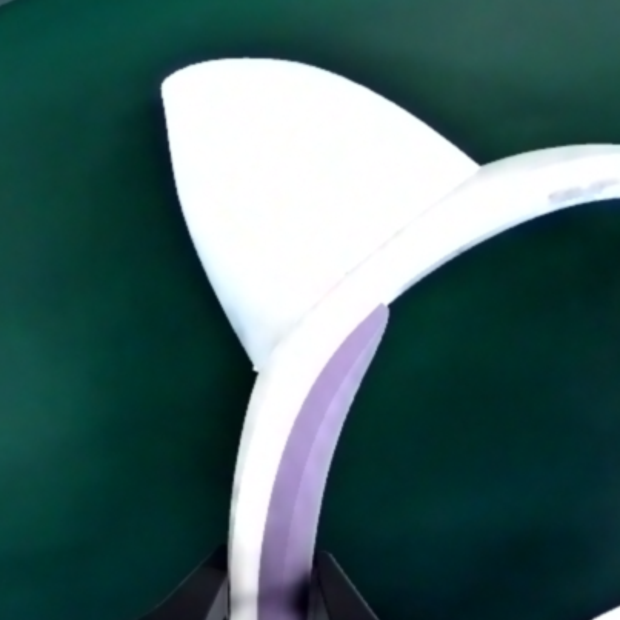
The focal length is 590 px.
**Which would the camera see as farther away: the spot at pixel 494,103 or the spot at pixel 306,322? Reply in plain English.**
Probably the spot at pixel 494,103.

**Range to the white headphones at pixel 277,219? I need it in millimeters. Reply in plain English.**
The white headphones at pixel 277,219 sit about 84 millimetres away.

**Does the camera see the spot at pixel 151,393 at a greater distance than the spot at pixel 230,225? Write 1 for yes and 0 for no.**
1

**Work out how far the spot at pixel 51,70 is from the camera's viewpoint. I need it in millimeters. Reply in plain English.**
It's 97 millimetres away.

